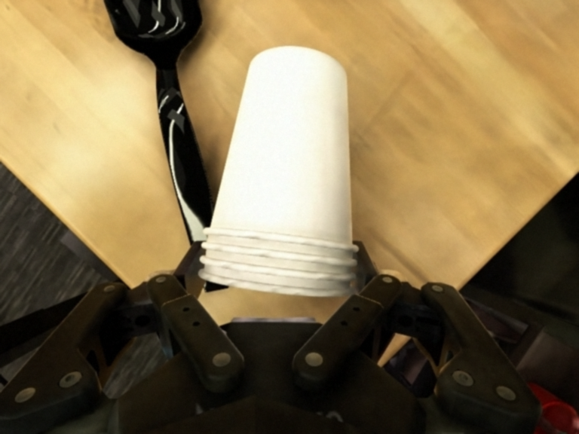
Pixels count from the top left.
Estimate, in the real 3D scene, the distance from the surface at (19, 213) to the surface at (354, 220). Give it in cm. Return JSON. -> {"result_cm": 137.8}
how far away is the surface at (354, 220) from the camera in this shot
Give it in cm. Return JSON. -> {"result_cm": 21.9}
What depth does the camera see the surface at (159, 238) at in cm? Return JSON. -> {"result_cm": 21.6}
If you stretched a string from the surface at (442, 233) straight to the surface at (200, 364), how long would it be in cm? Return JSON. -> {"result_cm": 18.6}
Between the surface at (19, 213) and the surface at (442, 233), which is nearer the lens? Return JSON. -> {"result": "surface at (442, 233)"}
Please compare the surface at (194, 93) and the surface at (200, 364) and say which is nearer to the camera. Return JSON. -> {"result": "surface at (200, 364)"}
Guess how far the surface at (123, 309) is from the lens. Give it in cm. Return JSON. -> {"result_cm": 12.6}
